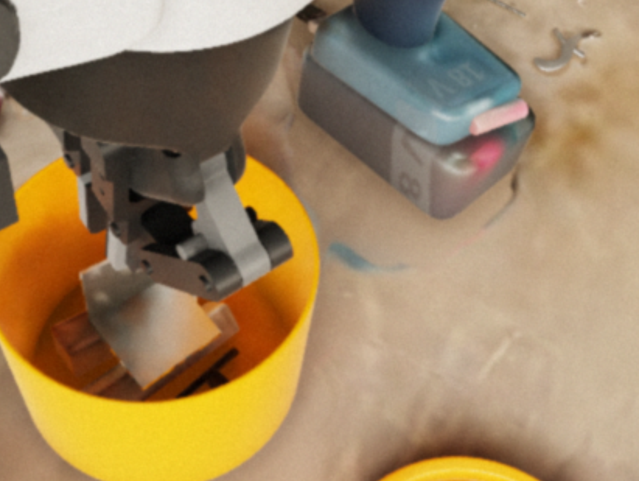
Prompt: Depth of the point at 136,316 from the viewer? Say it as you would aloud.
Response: three hundred seventy-six millimetres

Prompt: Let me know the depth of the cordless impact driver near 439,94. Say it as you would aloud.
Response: four hundred ten millimetres

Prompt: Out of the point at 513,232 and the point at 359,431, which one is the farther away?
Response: the point at 513,232

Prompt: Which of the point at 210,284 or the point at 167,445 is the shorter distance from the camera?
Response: the point at 210,284

